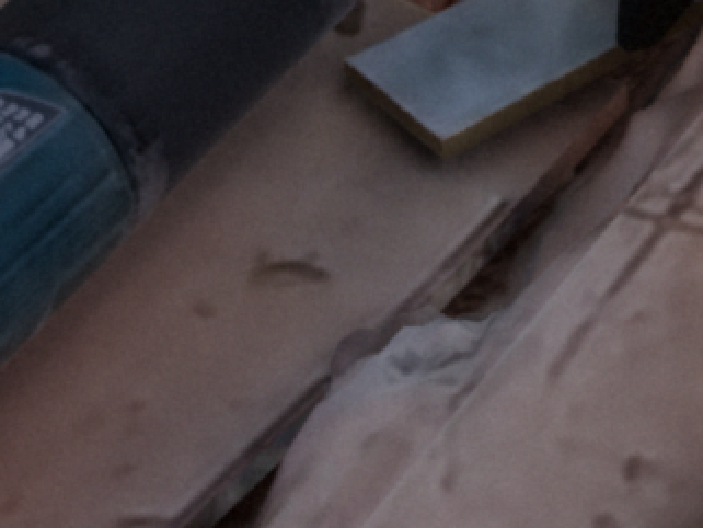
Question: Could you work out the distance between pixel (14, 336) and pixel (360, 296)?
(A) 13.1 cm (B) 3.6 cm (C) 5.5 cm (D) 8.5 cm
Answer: (D)

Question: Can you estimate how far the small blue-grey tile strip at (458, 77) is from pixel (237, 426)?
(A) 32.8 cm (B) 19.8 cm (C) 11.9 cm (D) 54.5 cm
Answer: (C)

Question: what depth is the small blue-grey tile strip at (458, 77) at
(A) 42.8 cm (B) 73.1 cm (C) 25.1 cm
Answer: (B)

